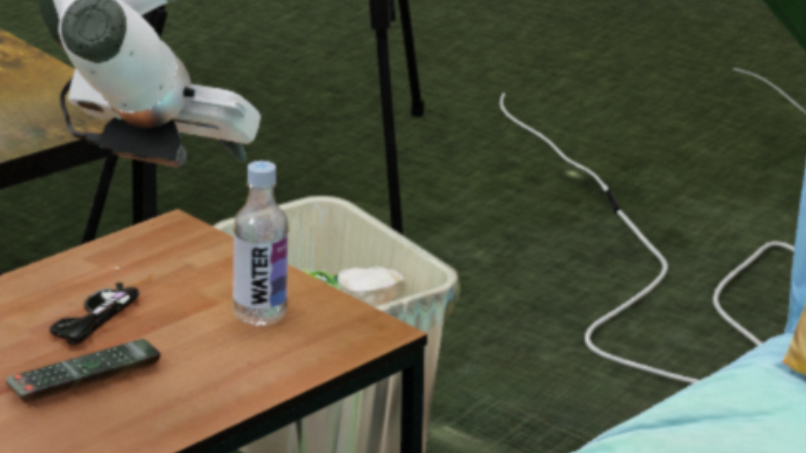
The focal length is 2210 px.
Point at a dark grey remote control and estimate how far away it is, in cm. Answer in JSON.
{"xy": [72, 379], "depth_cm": 247.7}
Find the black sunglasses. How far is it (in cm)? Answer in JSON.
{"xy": [82, 327], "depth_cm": 258.7}
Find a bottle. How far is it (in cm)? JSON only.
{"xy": [260, 294], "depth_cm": 261.4}
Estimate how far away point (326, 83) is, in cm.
450.3
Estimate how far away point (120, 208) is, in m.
3.95
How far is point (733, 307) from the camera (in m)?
3.70
